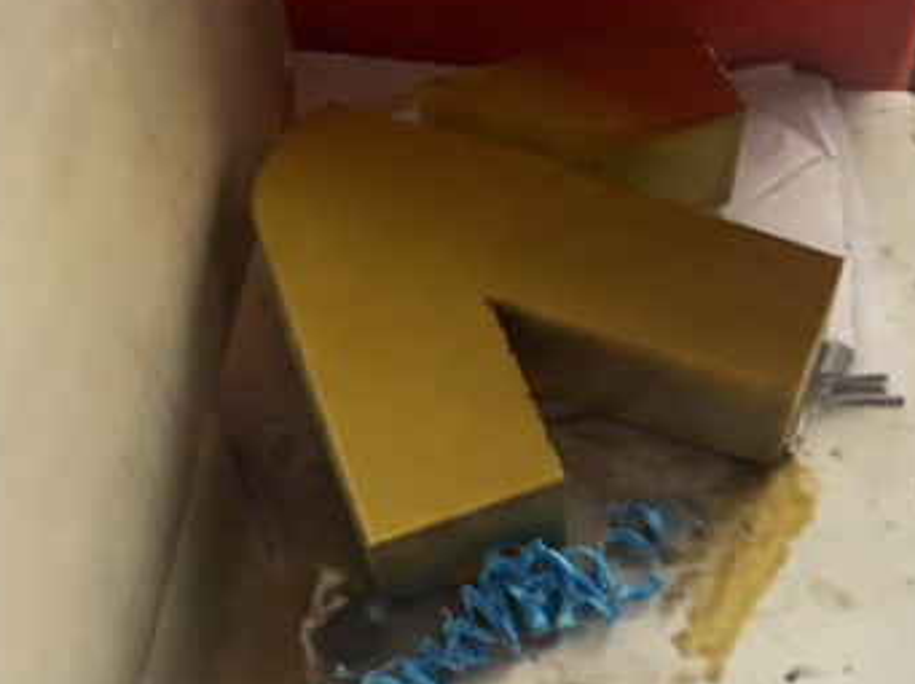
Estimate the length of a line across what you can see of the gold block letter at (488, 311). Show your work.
Actual size ≈ 19.6 cm
Opposite edges: (302, 378), (738, 222)
Apparent size = √((738 − 302)² + (378 − 222)²) = 463 px
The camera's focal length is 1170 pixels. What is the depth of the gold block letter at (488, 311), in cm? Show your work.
Depth = focal length × actual size ÷ apparent size = 1170 × 19.6 ÷ 463 = 49.5 cm
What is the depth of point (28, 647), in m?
0.345
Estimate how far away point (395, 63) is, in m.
0.629
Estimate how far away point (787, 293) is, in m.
0.486
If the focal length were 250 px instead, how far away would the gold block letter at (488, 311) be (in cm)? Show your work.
Depth = focal length × actual size ÷ apparent size = 250 × 19.6 ÷ 463 = 10.6 cm
